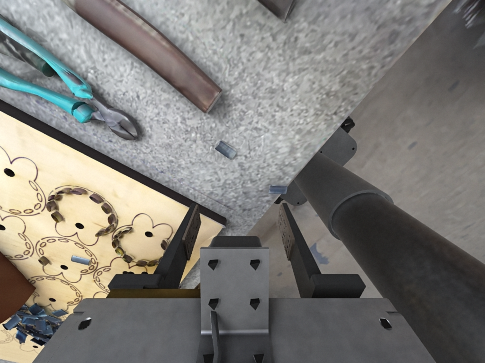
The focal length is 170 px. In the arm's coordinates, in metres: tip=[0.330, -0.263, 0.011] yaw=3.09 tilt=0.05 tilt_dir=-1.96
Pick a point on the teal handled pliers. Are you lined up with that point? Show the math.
Teal handled pliers: at (13, 42)
Spot straight below the gripper: (239, 186)
Error right in the picture ~ -0.201 m
Error up in the picture ~ 0.151 m
Picture right, in the arm's axes = (cos(yaw), sin(yaw)) = (cos(3.09), sin(3.09)) = (-0.999, 0.052)
Picture up, in the arm's axes = (-sin(yaw), cos(yaw)) = (-0.052, -0.999)
Move = error right * picture right + error up * picture up = -0.201 * (-0.999, 0.052) + 0.151 * (-0.052, -0.999) = (0.193, -0.161) m
Goal = tip + move = (0.330, -0.263) + (0.193, -0.161) = (0.523, -0.424) m
Length of the move = sqrt(0.193**2 + (-0.161)**2) = 0.251 m
Lined up (within 0.02 m)? 0.251 >= 0.02, so no
